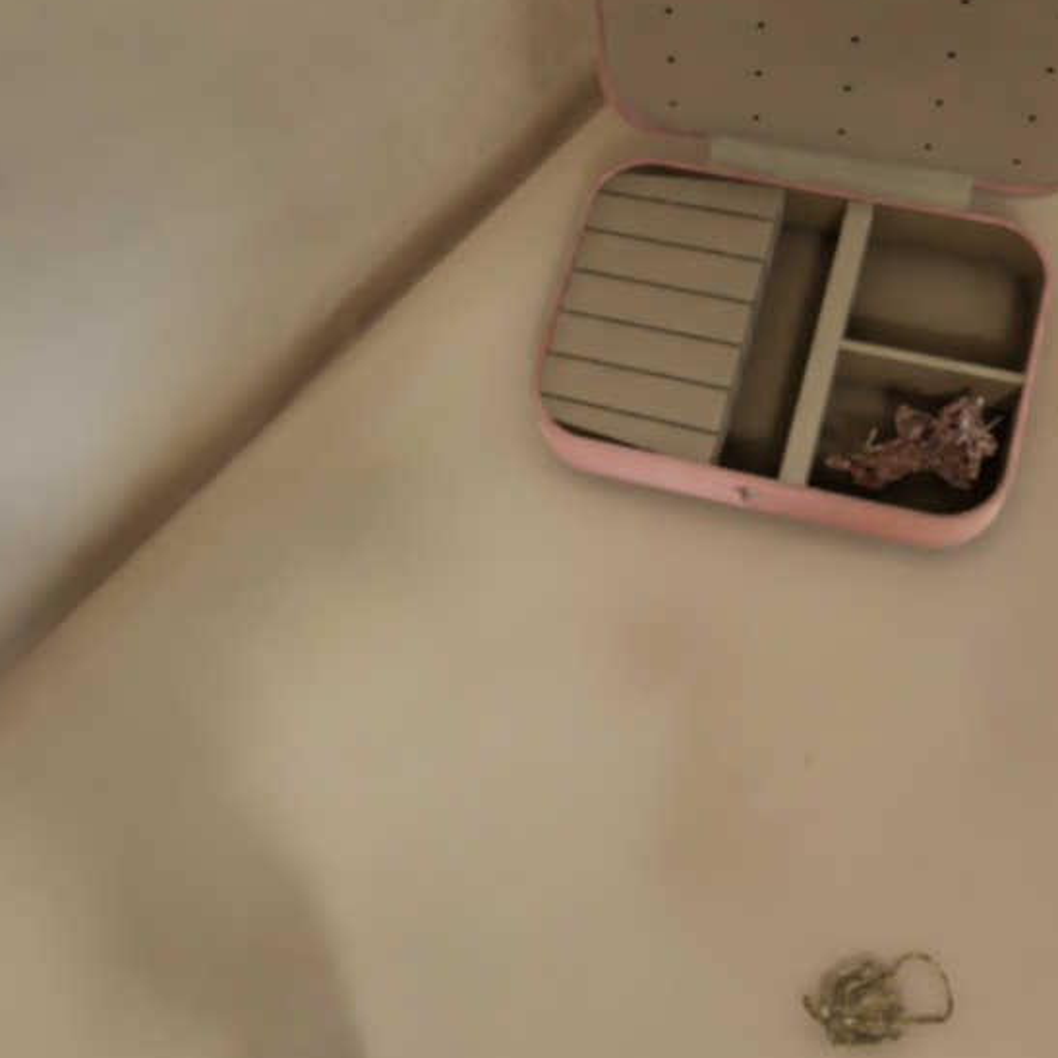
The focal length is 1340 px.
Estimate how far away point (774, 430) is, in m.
0.461
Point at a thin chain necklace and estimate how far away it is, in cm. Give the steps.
Position in the image: (865, 983)
Endpoints: (820, 1025), (945, 975)
Size in pixels = sqrt((945 - 820)^2 + (1025 - 975)^2) = 135 px
Physical size: about 4.1 cm
Depth = focal length * physical size / size in pixels = 1340 * 4.1 / 135 = 40.7 cm
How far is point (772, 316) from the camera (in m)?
0.473
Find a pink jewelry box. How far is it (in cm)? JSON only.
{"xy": [1022, 4], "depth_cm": 36.5}
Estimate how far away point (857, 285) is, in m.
0.472
